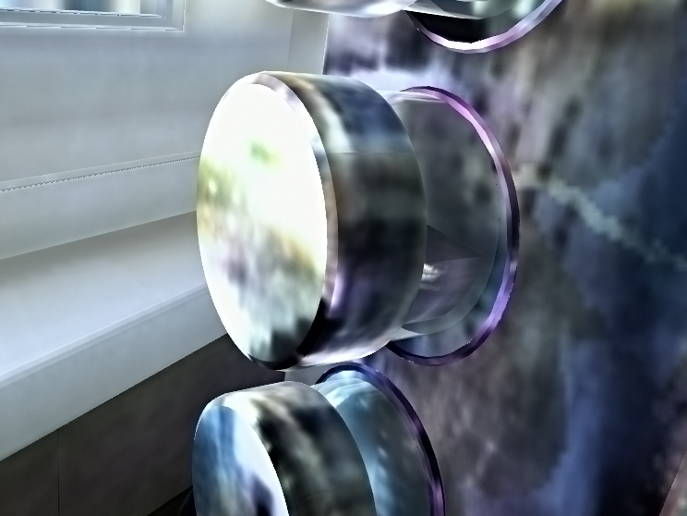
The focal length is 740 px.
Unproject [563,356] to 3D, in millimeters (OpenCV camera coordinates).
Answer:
(34, 15, 111)

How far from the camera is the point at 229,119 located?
120mm

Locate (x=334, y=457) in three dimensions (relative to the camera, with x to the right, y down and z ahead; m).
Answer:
(-0.002, 0.035, 0.128)

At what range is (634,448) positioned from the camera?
0.335ft

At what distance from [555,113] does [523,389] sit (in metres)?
0.044

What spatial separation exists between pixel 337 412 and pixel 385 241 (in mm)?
46

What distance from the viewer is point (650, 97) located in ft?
0.314

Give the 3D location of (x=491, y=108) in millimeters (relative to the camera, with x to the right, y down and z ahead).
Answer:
(24, -24, 119)

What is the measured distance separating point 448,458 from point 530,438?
2.3 cm

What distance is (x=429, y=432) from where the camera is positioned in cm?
14.1

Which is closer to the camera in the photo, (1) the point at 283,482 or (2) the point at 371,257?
(2) the point at 371,257

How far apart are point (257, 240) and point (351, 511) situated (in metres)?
0.049

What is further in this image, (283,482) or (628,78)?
(283,482)

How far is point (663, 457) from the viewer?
0.099m

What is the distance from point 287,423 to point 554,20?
0.078m

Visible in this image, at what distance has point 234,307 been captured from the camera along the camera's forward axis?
0.124 m

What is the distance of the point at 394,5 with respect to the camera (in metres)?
0.100

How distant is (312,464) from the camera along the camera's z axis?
0.411ft

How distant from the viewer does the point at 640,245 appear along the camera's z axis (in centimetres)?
9.8

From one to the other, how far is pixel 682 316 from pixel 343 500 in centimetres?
6.3

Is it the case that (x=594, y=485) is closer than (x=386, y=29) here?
Yes
